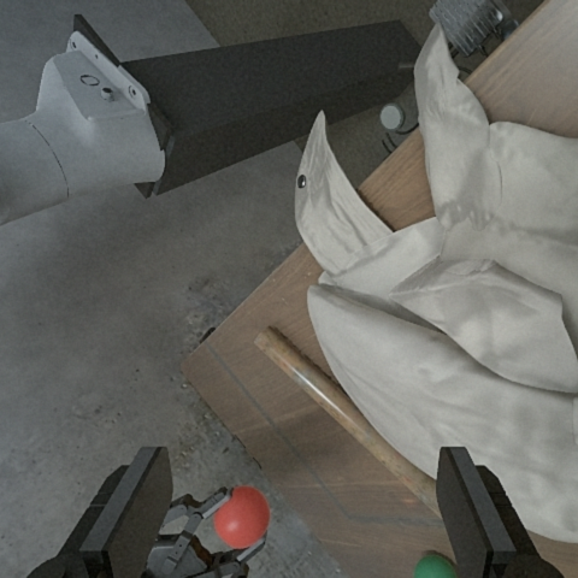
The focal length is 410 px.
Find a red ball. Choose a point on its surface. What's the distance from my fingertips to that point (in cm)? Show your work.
Where the fingertips would meet: at (304, 455), depth ≈ 13.7 cm
Red ball: at (242, 525), depth ≈ 44.0 cm
Forward = object depth - fingertip depth = 44.0 - 13.7 = 30.3 cm
Right of the fingertips ≈ -7.7 cm
Down from the fingertips ≈ 19.6 cm
Straight-line distance = √(forward² + right² + down²) = √(30.3² + (-7.7)² + 19.6²) = 36.9 cm
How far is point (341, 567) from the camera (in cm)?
105.9
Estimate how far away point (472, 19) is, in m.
0.727
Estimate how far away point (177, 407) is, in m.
0.999
